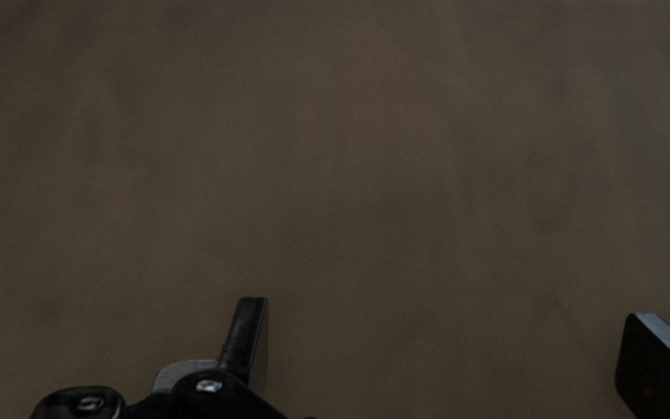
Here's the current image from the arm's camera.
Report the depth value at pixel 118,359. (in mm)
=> 190 mm from the camera.
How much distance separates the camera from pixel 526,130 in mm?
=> About 256 mm.
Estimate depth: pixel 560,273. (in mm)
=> Roughly 211 mm.
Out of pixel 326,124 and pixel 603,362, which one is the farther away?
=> Pixel 326,124 is further away.
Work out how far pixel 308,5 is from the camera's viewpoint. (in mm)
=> That's 311 mm.
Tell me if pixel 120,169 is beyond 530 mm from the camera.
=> no
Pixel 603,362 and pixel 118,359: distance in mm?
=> Close to 143 mm.
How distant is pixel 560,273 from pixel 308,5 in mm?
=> My estimate is 178 mm.
